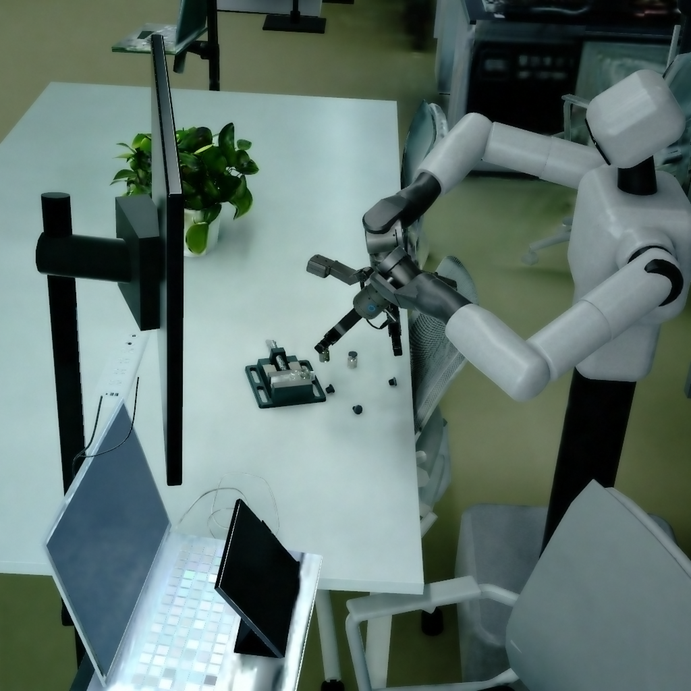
<question>How far does the camera sit from the tablet at pixel <252, 582>? A rough figure will do. Use a full sentence.</question>
<answer>The estimated depth of the tablet at pixel <252, 582> from the camera is 1.5 m.</answer>
<question>Say the depth of the white power socket strip at pixel <127, 351>. A rough figure will do. Use a full sentence.</question>
<answer>From the lens, the white power socket strip at pixel <127, 351> is about 2.4 m away.</answer>
<question>Seen from the camera, which is farther off, the bench vise at pixel <293, 392> or the green potted plant at pixel <200, 181>? Use a full sentence.</question>
<answer>Depth comparison of the bench vise at pixel <293, 392> and the green potted plant at pixel <200, 181>: the farther is the green potted plant.</answer>
